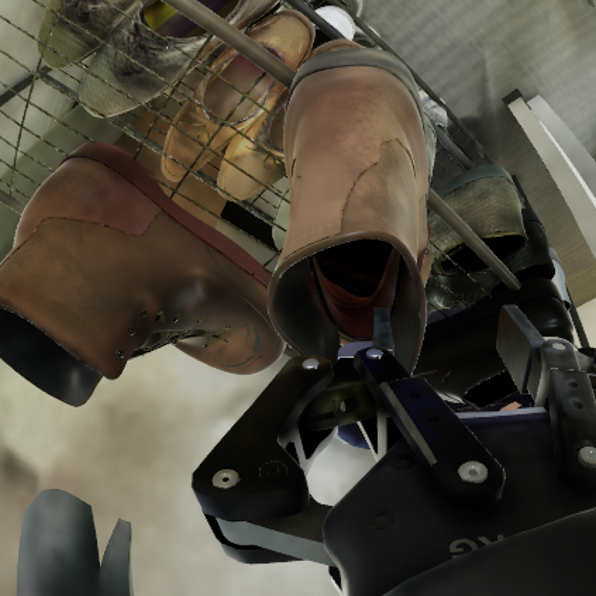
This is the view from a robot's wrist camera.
Given the surface at (90,90) and the brown boot seen at (196,286), return the one closer to the camera.
Options: the brown boot seen at (196,286) | the surface at (90,90)
the brown boot seen at (196,286)
How far away does the surface at (140,365) sit from the point where this was shot?
Options: 0.288 meters | 0.631 meters | 0.060 meters | 0.131 meters
0.631 meters
Estimate the camera's range to the surface at (178,175).
Options: 0.504 meters | 0.143 meters | 0.076 meters | 0.269 meters
0.504 meters
Please report how much more distance separates the camera from the surface at (312,76) than from the surface at (452,489).
Options: 0.051 meters | 0.144 meters | 0.086 meters
0.144 meters
